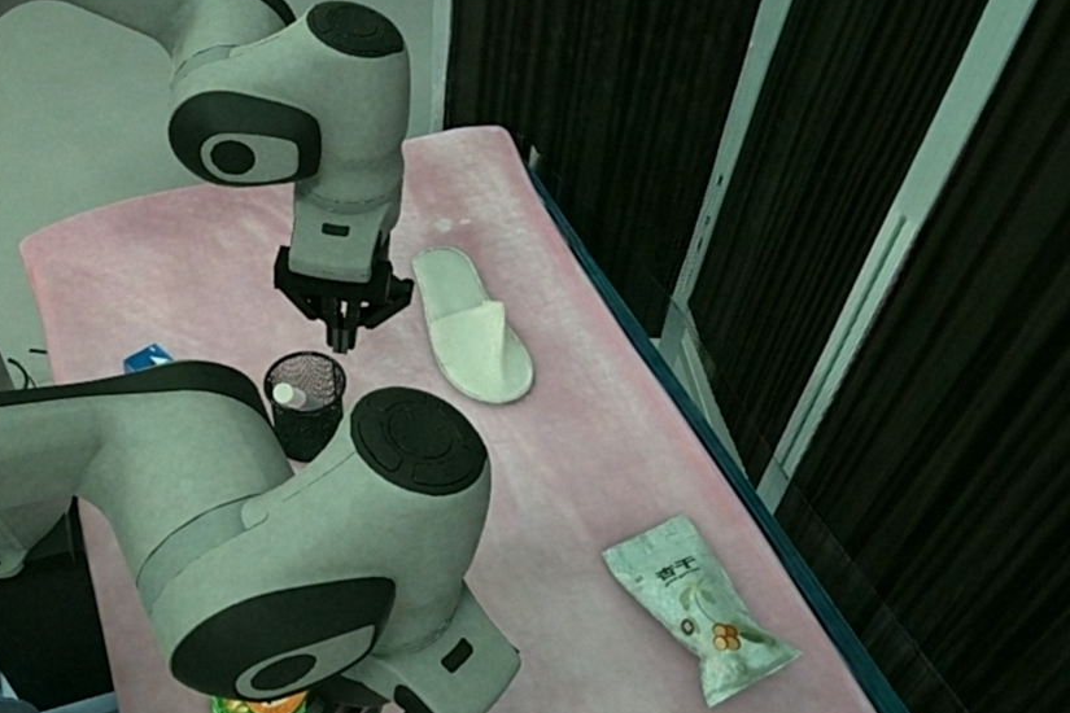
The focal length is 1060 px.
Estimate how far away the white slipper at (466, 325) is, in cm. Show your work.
Actual span ≈ 9.8 cm
Edges: (432, 343), (503, 308)
Apparent span = √((503 - 432)² + (343 - 308)²) = 79 px
Depth = focal length × actual span / apparent span = 1060 × 9.8 / 79 = 131.5 cm
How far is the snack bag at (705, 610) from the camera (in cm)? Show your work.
Actual span ≈ 19.2 cm
Edges: (647, 530), (756, 680)
Apparent span = √((756 - 647)² + (680 - 530)²) = 185 px
Depth = focal length × actual span / apparent span = 1060 × 19.2 / 185 = 110.0 cm
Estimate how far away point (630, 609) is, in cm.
107.7
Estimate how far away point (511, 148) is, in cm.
158.4
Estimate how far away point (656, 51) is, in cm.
165.9
